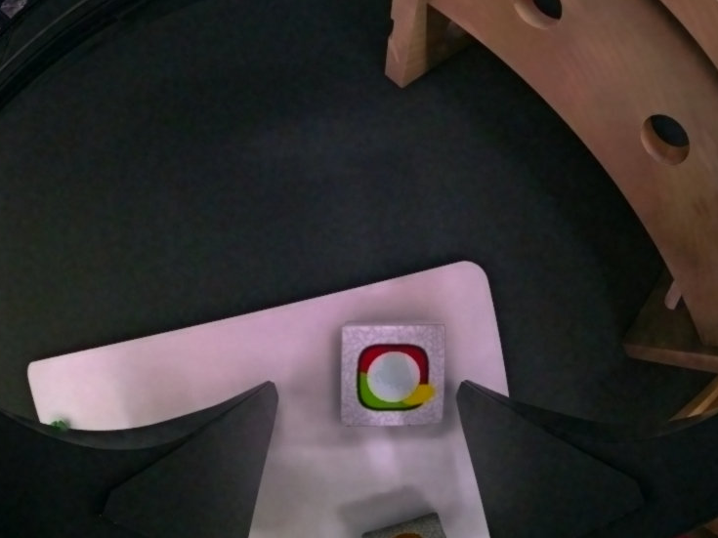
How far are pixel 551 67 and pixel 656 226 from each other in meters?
0.065

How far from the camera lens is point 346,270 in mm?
142

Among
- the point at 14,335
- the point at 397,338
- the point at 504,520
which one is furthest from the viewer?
the point at 14,335

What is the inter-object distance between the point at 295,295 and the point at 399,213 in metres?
0.058

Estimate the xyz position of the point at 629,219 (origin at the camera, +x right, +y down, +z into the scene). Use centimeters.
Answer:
(15.6, -2.8, 14.4)

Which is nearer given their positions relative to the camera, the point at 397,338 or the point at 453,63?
the point at 397,338

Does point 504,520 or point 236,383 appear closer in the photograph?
point 504,520

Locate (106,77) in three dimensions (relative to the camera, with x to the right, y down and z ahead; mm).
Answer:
(-173, -130, 152)

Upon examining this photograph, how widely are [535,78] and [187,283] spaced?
6.53 inches

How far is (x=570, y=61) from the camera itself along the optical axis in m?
0.070

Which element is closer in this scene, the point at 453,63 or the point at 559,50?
the point at 559,50

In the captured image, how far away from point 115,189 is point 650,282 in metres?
0.311

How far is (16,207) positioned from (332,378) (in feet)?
0.844

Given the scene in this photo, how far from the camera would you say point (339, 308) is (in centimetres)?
13.2

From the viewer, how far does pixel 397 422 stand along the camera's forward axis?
108mm

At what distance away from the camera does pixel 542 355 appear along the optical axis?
0.454 feet

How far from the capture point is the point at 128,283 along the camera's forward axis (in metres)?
0.141

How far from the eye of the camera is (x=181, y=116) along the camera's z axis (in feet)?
0.487

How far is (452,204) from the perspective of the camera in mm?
144

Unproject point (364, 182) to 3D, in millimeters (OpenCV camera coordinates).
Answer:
(3, -39, 145)

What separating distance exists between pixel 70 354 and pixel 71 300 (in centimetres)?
3.2

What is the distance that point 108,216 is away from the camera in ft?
0.472

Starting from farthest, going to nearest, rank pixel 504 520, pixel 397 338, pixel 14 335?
pixel 14 335
pixel 397 338
pixel 504 520
